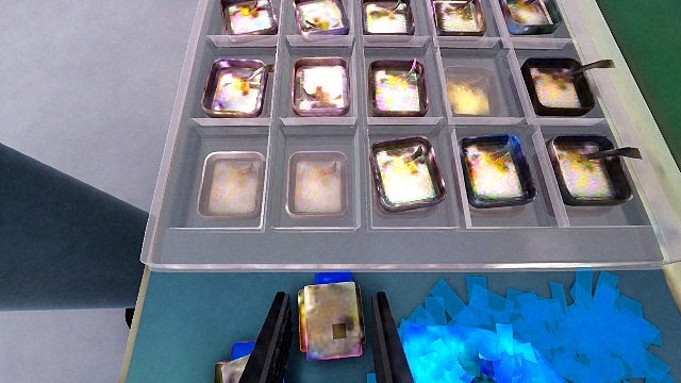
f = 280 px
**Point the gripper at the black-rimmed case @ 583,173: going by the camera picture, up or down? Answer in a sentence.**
In the wrist camera image, pointing straight at the black-rimmed case @ 583,173 requires the gripper to move up.

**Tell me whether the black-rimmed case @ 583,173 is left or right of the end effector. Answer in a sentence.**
In this image, the black-rimmed case @ 583,173 sits on the gripper's right.

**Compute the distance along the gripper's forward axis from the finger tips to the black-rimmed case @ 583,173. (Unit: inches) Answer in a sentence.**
Along the tool axis, the black-rimmed case @ 583,173 sits beyond the tool tip by 2.2 inches.

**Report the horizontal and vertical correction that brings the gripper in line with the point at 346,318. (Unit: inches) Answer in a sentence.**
The horizontal and vertical correction to target the point at 346,318 is 0.3 inches to the right and 0.6 inches down.

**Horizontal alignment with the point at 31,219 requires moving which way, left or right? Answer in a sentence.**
To reach the point at 31,219, the hand has to go left.

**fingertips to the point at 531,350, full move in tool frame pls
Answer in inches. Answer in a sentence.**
The TCP reaches the point at 531,350 after a tool-frame translation of 4.2 inches to the right, 1.1 inches down and 0.3 inches forward.

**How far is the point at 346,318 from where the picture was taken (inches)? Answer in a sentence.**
The distance from the camera to the point at 346,318 comes out to 6.1 inches.

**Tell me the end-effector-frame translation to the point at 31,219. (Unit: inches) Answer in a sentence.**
In the end effector's own frame, reaching the point at 31,219 takes a move of 12.1 inches to the left, 0.5 inches down and 5.9 inches forward.

